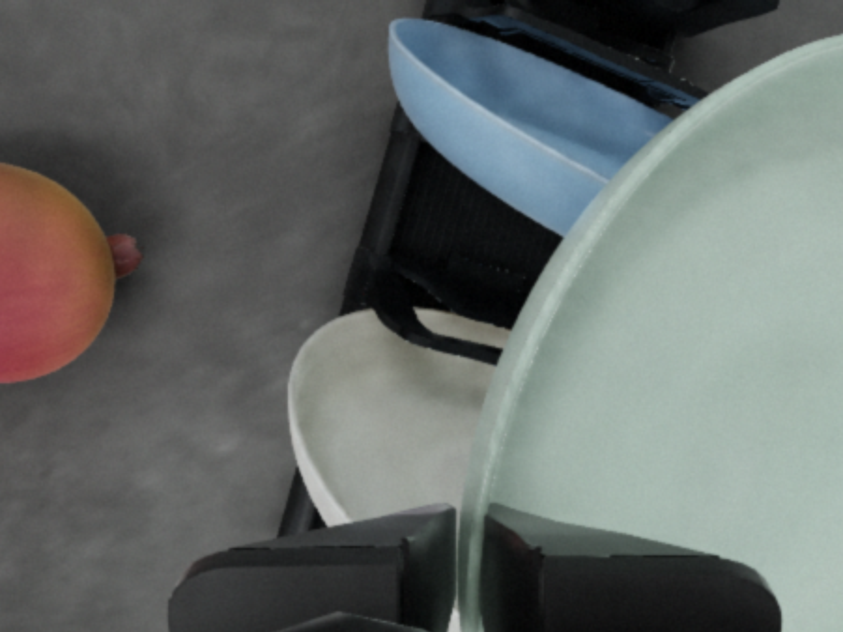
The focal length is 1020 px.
For the tool tip to get to the fruit, move it 145 mm to the left, 32 mm up and 138 mm forward.
